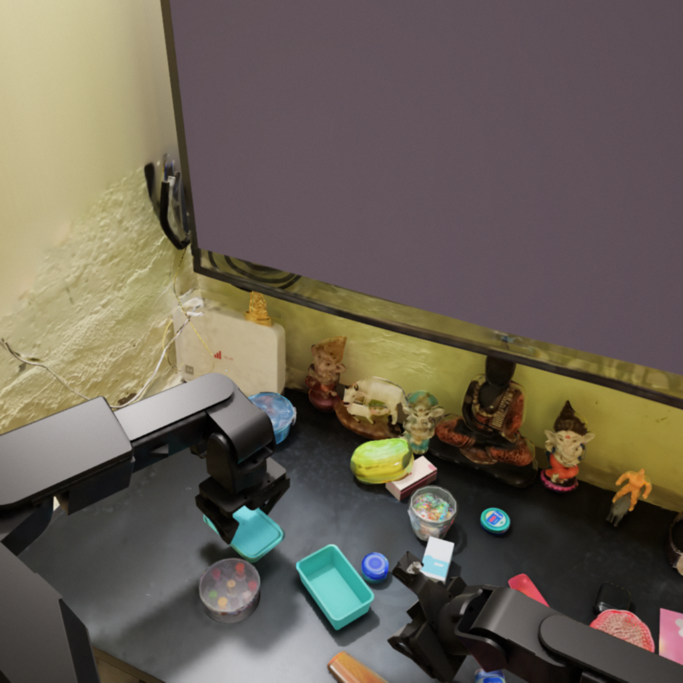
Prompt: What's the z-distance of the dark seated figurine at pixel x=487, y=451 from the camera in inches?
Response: In this image, the depth of the dark seated figurine at pixel x=487, y=451 is roughly 45.8 in.

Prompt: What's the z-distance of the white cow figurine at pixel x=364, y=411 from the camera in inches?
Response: In this image, the depth of the white cow figurine at pixel x=364, y=411 is roughly 48.1 in.

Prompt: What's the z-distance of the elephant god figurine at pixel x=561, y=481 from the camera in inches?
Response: In this image, the depth of the elephant god figurine at pixel x=561, y=481 is roughly 44.6 in.

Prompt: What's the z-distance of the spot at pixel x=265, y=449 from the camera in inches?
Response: In this image, the depth of the spot at pixel x=265, y=449 is roughly 35.9 in.

